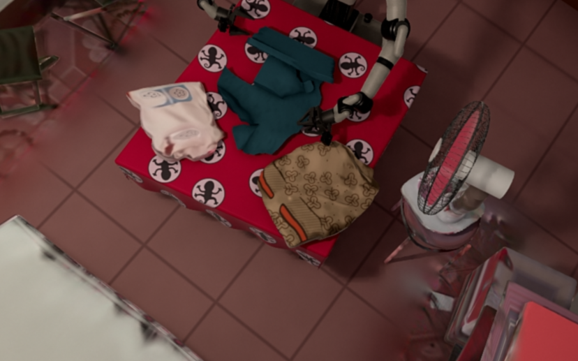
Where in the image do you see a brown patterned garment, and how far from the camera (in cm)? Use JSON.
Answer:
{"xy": [323, 191], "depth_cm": 238.3}

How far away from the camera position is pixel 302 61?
2501 mm

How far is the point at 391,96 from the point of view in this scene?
257.3cm

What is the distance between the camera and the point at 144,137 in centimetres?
243.0

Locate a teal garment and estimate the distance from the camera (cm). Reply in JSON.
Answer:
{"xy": [301, 67], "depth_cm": 249.0}

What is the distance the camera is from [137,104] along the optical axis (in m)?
2.365

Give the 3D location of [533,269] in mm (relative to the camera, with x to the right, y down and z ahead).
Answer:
(929, 336, 2451)

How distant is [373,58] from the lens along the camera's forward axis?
8.610 ft

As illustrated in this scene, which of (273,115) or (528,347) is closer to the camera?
(528,347)

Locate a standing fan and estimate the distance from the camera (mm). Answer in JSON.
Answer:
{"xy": [449, 209], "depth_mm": 2392}

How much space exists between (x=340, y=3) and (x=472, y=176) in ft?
3.574

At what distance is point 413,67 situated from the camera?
262.7cm

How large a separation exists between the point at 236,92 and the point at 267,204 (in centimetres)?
47.8

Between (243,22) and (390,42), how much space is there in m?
0.659

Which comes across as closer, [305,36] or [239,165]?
[239,165]

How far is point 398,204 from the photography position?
288.1 centimetres

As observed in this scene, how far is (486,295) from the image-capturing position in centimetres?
241.2

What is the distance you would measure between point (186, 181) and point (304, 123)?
0.479 meters

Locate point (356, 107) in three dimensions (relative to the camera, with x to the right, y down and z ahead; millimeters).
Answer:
(238, -257, 2292)
